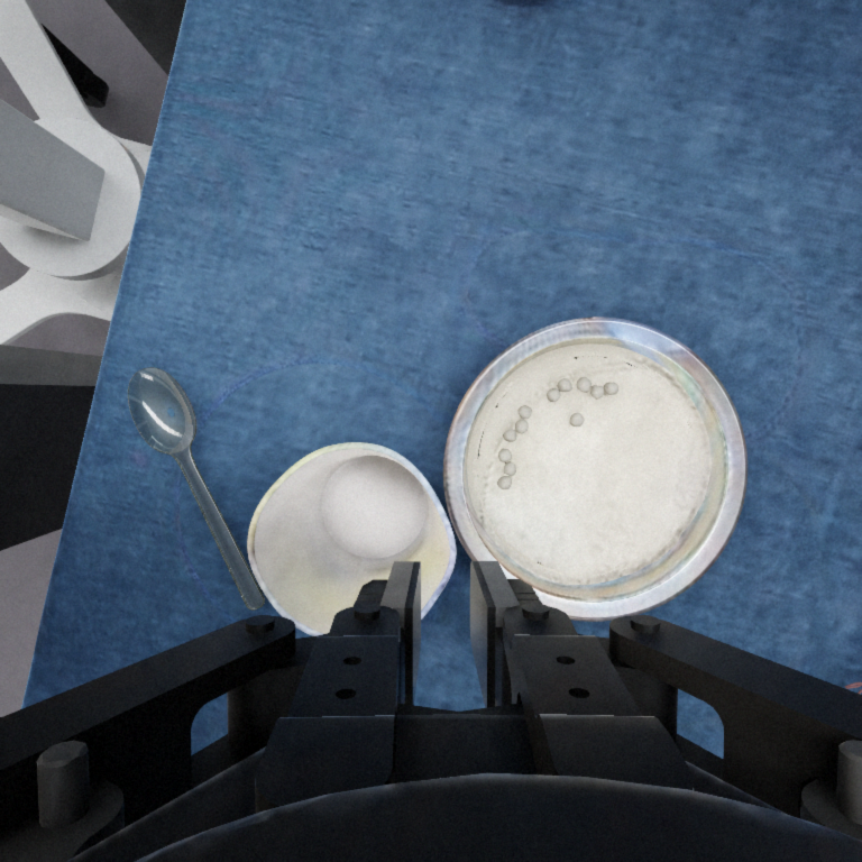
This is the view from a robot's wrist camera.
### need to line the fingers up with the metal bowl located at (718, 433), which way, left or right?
right

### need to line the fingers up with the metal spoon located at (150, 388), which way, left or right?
left

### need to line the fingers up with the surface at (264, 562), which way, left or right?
left

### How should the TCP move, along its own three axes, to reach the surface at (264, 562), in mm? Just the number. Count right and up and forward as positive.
(-68, -12, 84)

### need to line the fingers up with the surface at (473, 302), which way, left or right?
right

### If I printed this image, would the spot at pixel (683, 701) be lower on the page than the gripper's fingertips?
yes

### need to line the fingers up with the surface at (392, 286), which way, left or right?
left

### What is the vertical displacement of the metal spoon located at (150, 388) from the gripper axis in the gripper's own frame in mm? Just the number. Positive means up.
56

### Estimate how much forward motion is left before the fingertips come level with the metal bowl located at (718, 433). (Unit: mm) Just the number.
127

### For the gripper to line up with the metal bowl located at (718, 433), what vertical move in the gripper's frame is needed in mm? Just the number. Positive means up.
35

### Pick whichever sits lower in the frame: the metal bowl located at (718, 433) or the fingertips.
the fingertips

